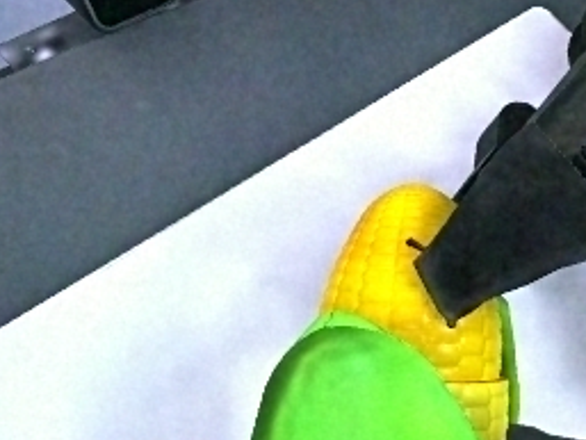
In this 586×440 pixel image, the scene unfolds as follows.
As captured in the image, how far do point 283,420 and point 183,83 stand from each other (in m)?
0.215

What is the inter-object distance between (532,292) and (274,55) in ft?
0.544

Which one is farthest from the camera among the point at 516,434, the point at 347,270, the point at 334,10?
the point at 334,10

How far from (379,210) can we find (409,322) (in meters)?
0.025

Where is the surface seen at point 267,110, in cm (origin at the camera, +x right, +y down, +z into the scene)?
(-0.8, -5.1, 25.7)

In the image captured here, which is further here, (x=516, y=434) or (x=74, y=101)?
(x=74, y=101)

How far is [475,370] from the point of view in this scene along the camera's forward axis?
0.091 m

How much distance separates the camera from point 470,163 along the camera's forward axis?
0.243 metres

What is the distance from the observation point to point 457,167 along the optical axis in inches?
9.53

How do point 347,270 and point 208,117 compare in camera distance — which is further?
point 208,117

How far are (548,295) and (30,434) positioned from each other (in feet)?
0.656

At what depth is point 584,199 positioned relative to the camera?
8.2 cm

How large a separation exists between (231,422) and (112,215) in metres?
0.095

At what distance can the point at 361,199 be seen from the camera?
0.235 metres

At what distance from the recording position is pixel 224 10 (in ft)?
0.904

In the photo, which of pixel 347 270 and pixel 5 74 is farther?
pixel 5 74

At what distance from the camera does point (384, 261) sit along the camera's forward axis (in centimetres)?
9.8

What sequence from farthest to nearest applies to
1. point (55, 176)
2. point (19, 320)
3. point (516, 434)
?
point (55, 176), point (19, 320), point (516, 434)

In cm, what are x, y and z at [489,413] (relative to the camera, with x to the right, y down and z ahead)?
(3.5, 3.4, 9.0)

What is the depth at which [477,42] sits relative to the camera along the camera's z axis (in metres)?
0.269

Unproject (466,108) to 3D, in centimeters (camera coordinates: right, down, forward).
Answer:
(8.8, -5.6, 25.4)

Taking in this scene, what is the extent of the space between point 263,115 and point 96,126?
2.69 inches

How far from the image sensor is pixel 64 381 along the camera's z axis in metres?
0.209
